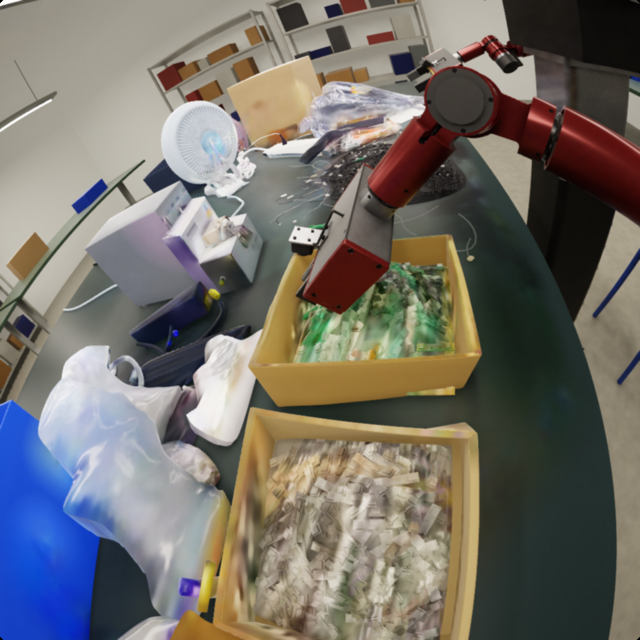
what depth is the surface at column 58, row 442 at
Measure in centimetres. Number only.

22.0

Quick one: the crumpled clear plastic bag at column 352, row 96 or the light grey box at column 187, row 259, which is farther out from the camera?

crumpled clear plastic bag

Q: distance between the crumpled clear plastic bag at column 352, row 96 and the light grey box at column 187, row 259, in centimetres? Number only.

83.0

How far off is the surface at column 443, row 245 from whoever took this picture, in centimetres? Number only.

37.2

